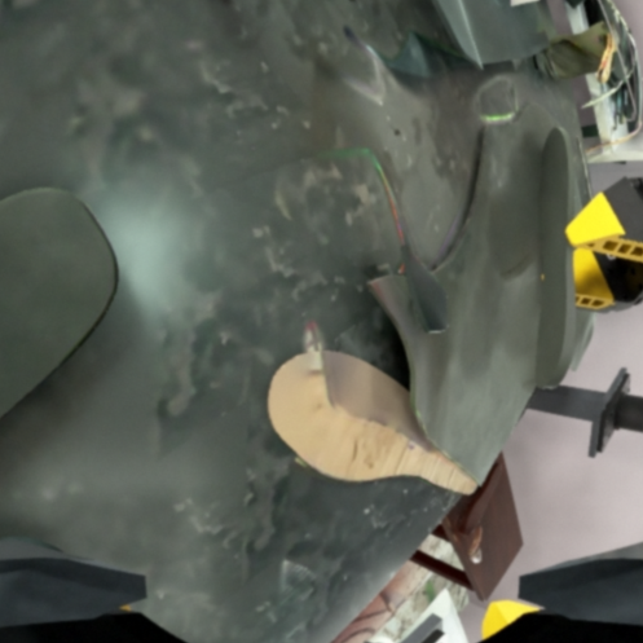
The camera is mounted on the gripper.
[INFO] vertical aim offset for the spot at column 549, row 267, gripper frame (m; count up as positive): 0.043
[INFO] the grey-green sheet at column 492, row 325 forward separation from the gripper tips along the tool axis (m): 0.243
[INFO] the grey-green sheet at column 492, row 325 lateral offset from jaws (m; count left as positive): -0.132
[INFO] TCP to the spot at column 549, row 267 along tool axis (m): 0.243
